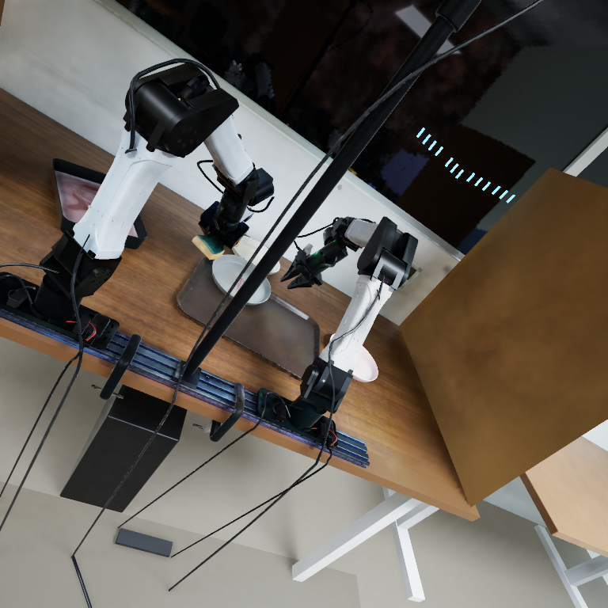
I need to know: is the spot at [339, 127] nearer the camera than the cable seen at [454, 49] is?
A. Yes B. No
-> B.
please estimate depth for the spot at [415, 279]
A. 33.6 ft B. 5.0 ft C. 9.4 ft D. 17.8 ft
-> B.
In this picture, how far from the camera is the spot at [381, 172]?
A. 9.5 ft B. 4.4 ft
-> B.
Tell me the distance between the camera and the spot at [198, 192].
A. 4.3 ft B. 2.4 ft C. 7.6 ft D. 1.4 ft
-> A.
